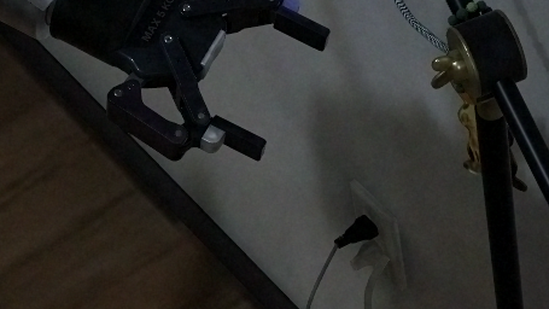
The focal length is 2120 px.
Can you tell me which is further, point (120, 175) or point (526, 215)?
point (120, 175)

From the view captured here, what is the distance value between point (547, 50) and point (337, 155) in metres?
0.56

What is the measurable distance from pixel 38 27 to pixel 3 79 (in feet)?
5.61

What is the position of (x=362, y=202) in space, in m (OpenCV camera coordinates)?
(0.091, 0.049, 2.196)

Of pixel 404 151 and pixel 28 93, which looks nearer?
pixel 404 151

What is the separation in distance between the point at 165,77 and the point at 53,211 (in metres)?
1.54

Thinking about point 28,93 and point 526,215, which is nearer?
point 526,215

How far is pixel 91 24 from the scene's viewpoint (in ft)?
4.50

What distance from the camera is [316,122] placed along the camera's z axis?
2.21 meters

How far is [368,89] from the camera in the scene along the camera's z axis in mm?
2035

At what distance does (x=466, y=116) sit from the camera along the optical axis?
137.5cm

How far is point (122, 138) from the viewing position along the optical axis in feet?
9.44

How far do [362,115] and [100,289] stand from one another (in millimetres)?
806

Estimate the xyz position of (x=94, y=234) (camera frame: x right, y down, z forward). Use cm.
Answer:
(-24.2, 10.8, 285.8)

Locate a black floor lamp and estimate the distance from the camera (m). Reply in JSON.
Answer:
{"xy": [495, 56], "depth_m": 1.264}

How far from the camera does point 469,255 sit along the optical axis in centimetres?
204.4

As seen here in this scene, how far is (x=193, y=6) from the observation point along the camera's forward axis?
138.9cm

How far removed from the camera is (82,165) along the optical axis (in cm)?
294.5
